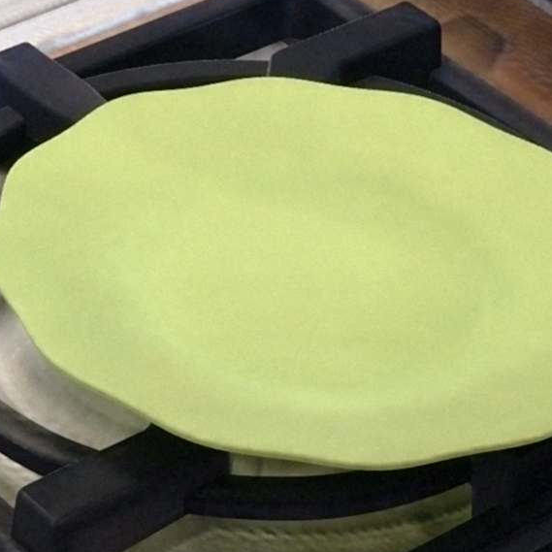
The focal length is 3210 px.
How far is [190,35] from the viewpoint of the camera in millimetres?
554

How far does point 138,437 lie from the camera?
1.474 feet

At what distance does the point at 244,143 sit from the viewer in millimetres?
497

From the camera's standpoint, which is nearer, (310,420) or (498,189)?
(310,420)

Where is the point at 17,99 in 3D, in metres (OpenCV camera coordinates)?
(-0.042, -0.029, 0.520)

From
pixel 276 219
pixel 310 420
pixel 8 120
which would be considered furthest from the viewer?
pixel 8 120

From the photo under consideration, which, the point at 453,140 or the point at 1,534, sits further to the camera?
the point at 453,140

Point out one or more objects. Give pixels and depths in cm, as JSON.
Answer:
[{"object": "yellow-green plate", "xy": [203, 241], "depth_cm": 48.0}]

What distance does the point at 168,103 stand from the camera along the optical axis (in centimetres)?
50.0

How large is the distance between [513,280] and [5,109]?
0.315ft

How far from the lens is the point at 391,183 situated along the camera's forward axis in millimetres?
494

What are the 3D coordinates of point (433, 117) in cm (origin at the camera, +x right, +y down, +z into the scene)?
(2.5, -2.5, 50.3)

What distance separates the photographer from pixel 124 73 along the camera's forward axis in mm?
533

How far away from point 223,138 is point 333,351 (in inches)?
2.02

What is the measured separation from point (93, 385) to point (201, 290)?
0.036m

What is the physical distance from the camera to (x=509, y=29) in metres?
0.598

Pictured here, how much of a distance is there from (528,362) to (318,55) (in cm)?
9.4

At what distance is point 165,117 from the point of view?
0.497m
